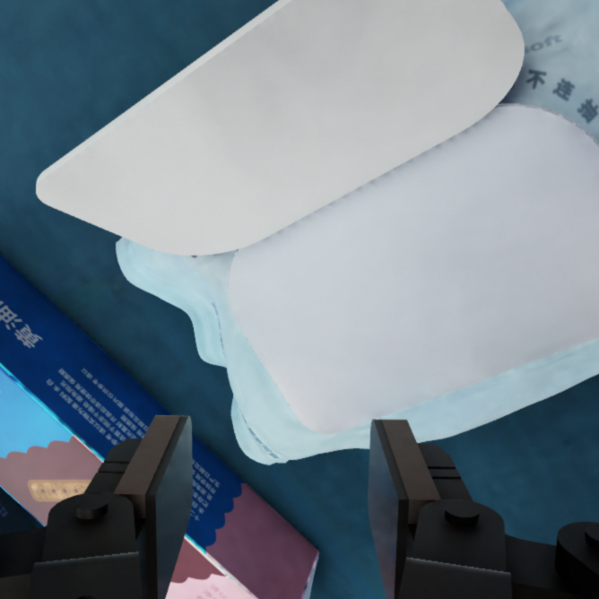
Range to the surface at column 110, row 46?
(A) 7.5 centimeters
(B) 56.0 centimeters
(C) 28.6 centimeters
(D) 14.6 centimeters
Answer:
(C) 28.6 centimeters
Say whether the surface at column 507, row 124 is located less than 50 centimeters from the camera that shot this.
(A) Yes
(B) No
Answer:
(A) Yes
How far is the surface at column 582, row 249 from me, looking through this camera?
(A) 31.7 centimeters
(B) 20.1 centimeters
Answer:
(B) 20.1 centimeters
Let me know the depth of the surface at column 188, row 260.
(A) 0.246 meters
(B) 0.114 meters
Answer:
(A) 0.246 meters
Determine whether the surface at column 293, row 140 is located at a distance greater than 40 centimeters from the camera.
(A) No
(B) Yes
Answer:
(A) No
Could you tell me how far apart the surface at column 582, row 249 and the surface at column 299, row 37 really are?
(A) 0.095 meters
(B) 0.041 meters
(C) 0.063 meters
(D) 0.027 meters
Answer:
(A) 0.095 meters
